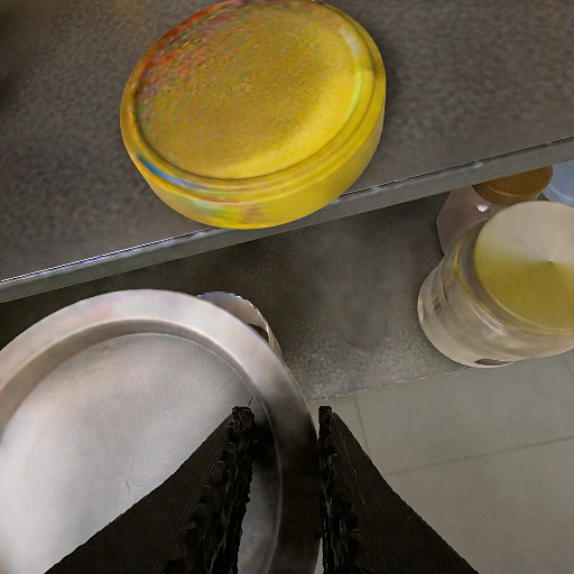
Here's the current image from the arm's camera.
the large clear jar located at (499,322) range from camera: 284mm
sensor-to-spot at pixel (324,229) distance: 482mm
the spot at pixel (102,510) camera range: 96mm
